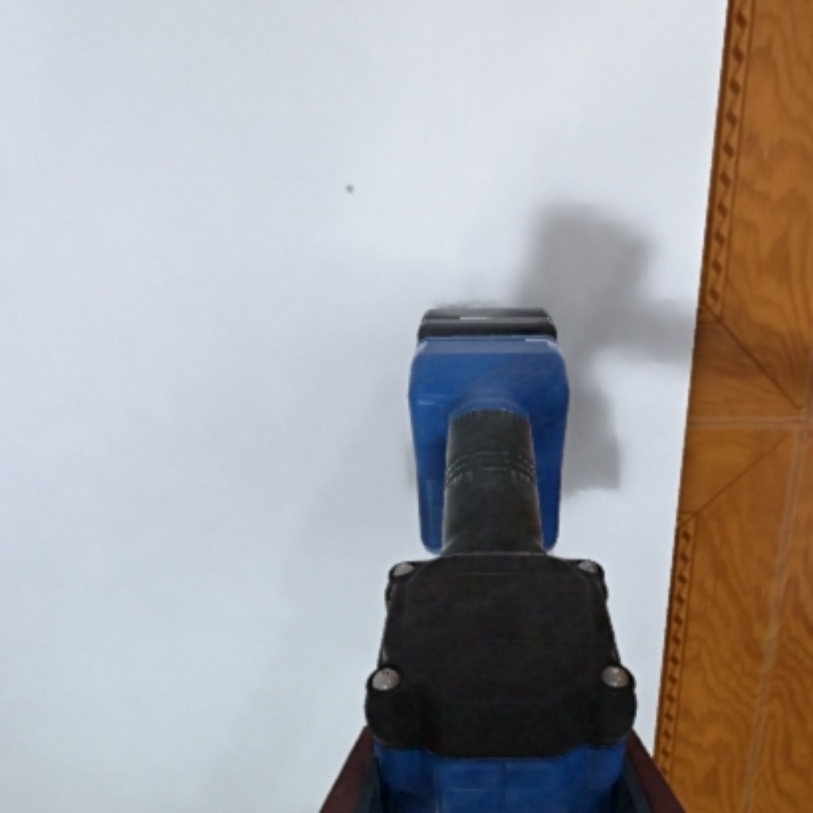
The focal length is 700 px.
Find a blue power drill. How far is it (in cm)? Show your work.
Location: (506, 706)
Endpoints: (373, 670), (630, 670)
Apparent size = 630 - 373 = 257 px
Actual size ≈ 5.2 cm
Depth = focal length × actual size / apparent size = 700 × 5.2 / 257 = 14.2 cm
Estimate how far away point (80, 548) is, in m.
0.46
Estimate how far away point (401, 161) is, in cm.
39.1
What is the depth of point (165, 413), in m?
0.43
